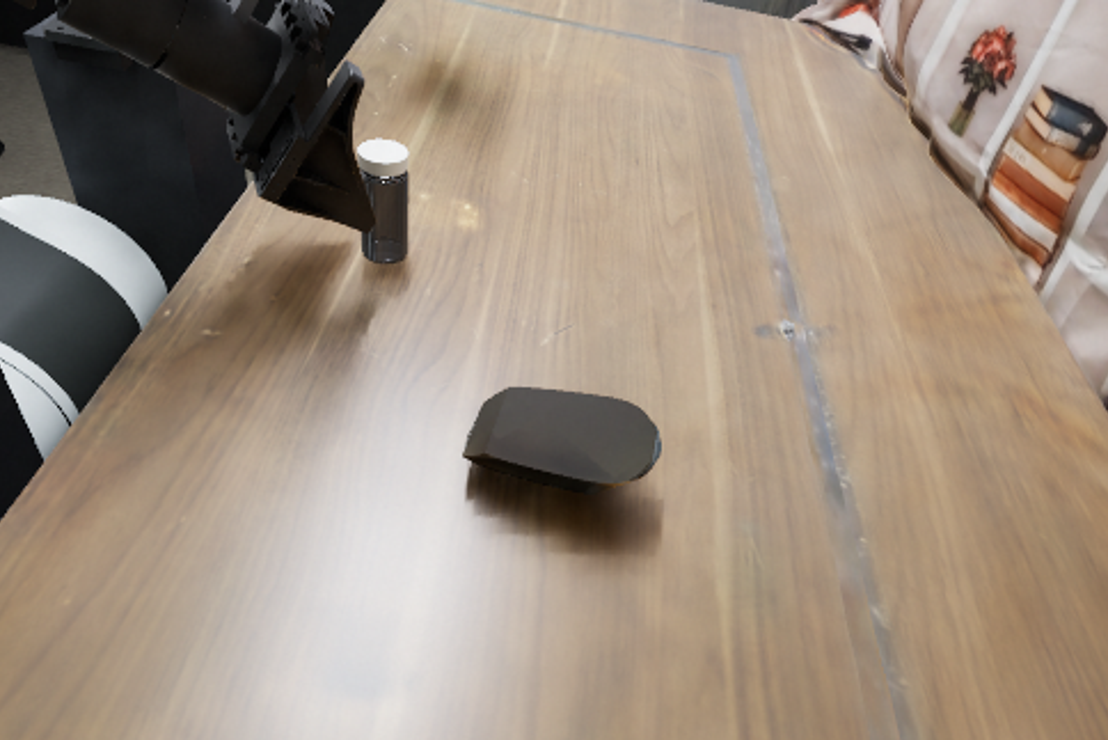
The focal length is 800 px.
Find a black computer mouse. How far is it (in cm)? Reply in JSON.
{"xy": [564, 434], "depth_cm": 47.5}
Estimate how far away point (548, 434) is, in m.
0.474
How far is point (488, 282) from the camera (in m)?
0.637
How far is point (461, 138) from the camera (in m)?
0.798
